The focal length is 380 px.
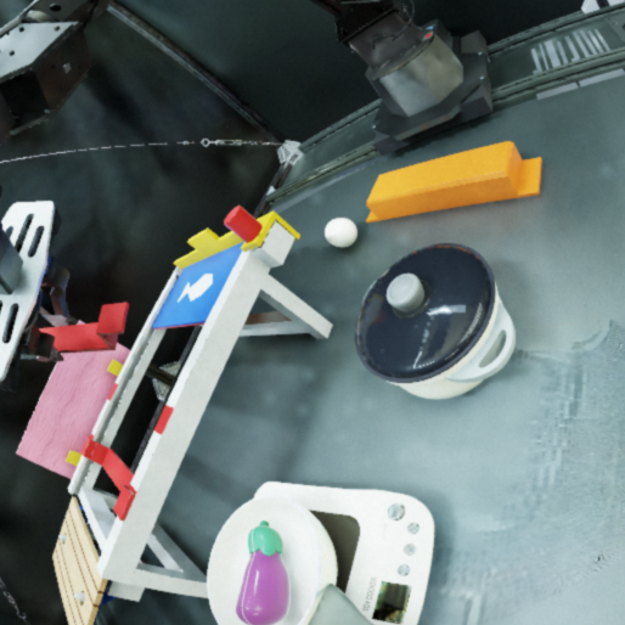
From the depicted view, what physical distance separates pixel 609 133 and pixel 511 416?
0.303 meters

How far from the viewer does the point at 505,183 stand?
12.72 inches

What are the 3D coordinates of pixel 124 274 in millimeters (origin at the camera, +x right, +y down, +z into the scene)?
(-323, -68, 600)

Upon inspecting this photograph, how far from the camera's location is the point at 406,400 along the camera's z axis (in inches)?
12.11

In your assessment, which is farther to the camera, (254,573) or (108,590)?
(108,590)

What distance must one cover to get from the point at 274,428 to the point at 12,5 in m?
0.955

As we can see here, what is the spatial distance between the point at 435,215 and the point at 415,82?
0.196 meters

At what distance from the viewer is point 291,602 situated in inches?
8.70

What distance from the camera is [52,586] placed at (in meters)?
0.424

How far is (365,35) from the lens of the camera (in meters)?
0.426

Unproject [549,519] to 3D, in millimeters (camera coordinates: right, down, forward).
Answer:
(147, 123, 178)

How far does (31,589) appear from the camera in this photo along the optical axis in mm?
396

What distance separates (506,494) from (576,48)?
57.7 centimetres

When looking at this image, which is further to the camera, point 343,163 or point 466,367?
point 343,163

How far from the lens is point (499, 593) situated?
0.555 feet

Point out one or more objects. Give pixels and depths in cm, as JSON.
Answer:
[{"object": "dark pot lid", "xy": [410, 309], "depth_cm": 25.8}, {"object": "cream round container", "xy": [493, 341], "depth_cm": 22.6}, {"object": "wooden panel", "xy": [84, 575], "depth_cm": 26.9}, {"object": "toy eggplant", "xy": [263, 580], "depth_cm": 21.4}, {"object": "table", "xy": [224, 316], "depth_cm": 33.9}]

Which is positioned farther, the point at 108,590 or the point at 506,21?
the point at 506,21

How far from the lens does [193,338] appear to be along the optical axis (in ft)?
2.144
